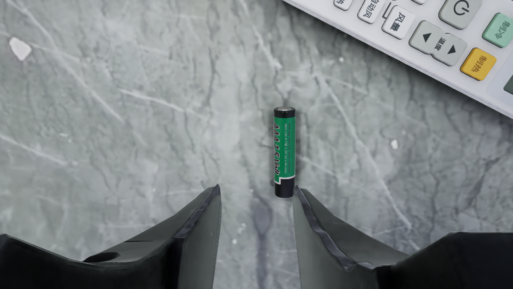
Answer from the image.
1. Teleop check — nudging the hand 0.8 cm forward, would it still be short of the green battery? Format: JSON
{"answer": true}
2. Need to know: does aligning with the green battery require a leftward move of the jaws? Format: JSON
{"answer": false}
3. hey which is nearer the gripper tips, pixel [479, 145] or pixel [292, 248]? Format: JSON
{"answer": "pixel [292, 248]"}
